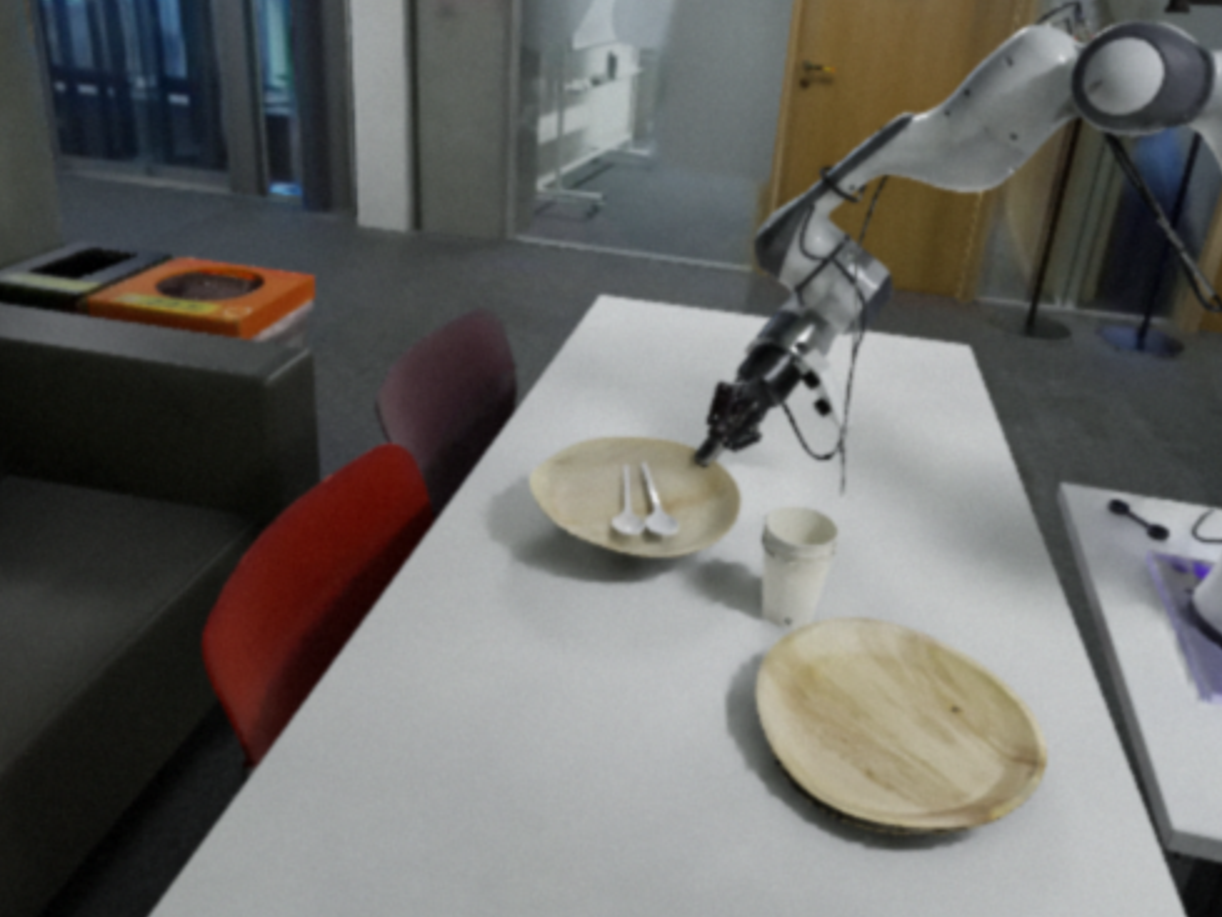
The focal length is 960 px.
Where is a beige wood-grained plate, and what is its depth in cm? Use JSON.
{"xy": [838, 715], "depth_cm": 89.1}
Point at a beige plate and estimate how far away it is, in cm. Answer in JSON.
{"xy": [586, 490], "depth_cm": 116.8}
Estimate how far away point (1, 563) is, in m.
1.565
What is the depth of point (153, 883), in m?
1.488
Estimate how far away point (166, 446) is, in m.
1.723
